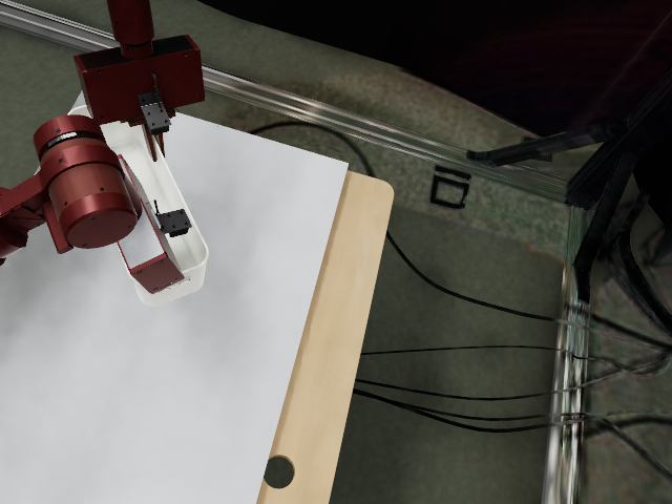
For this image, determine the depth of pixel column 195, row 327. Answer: About 96.0 centimeters from the camera.
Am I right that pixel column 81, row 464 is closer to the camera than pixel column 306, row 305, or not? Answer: Yes.
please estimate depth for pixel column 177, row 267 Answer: Around 70.5 centimeters.
